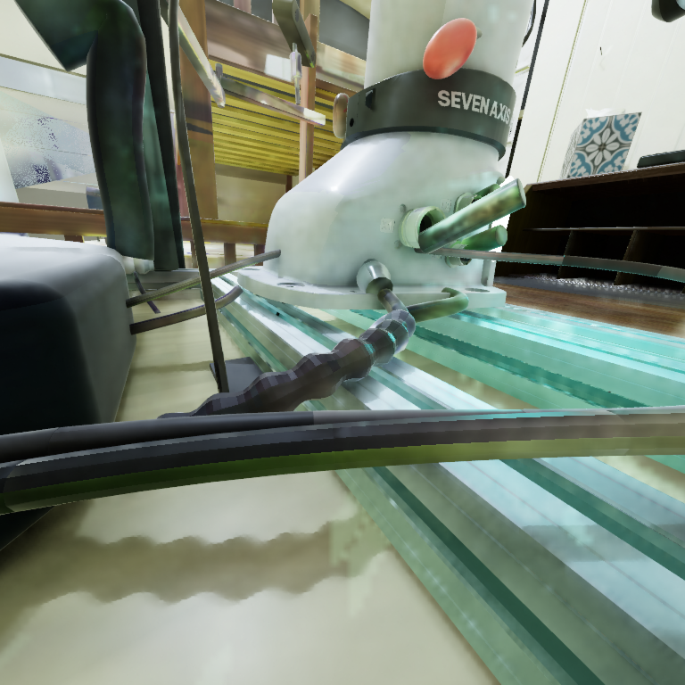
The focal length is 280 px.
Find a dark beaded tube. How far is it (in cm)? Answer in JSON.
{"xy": [291, 386], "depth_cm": 7.7}
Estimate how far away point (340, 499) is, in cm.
9.5
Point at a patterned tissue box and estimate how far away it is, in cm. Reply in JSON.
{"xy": [603, 147], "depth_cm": 68.3}
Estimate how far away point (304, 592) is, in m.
0.069
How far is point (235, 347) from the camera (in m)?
0.222
